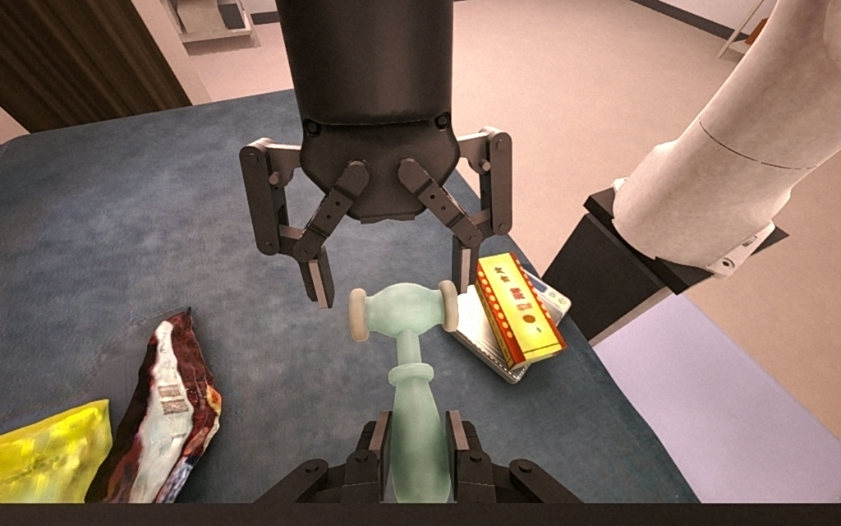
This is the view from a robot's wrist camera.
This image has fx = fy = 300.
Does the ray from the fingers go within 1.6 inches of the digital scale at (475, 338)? Nope
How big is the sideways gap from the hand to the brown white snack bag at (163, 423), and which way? Left by 7.7 inches
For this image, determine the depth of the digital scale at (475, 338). 12.4 inches
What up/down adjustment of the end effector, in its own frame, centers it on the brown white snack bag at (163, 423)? Down by 1.3 inches
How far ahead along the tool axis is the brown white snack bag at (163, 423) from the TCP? 2.8 inches
